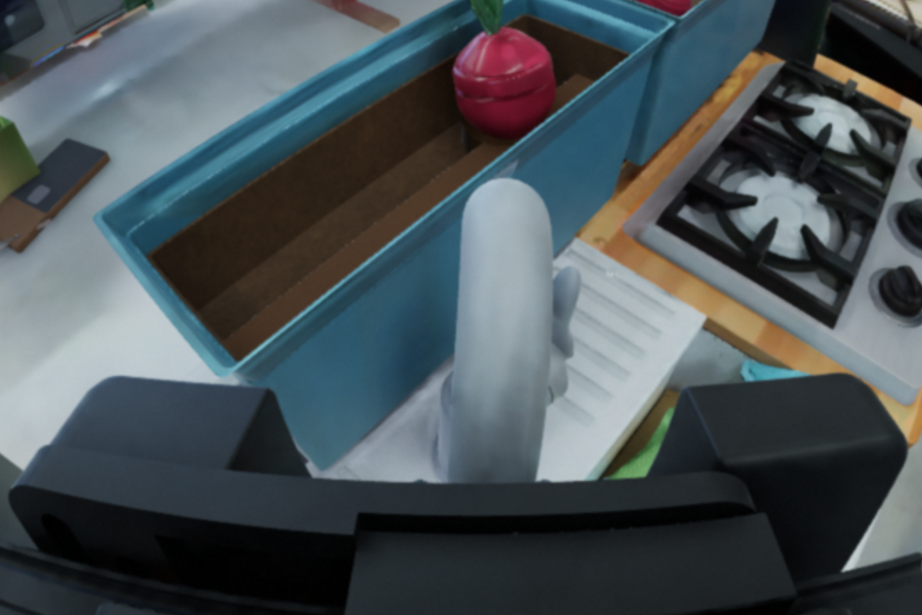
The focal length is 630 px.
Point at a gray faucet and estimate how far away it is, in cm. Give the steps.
Location: (512, 282)
Opposite edges: (456, 329), (551, 335)
Apparent span = √((551 - 456)² + (335 - 329)²) = 95 px
Real span ≈ 1.9 cm
Depth = focal length · real span / apparent span = 630 · 1.9 / 95 = 12.6 cm
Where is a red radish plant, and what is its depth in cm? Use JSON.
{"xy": [519, 84], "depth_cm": 27.8}
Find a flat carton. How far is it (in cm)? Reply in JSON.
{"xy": [73, 170], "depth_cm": 133.3}
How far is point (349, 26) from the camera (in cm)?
175.9
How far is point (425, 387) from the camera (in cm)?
34.5
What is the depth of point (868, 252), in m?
0.381
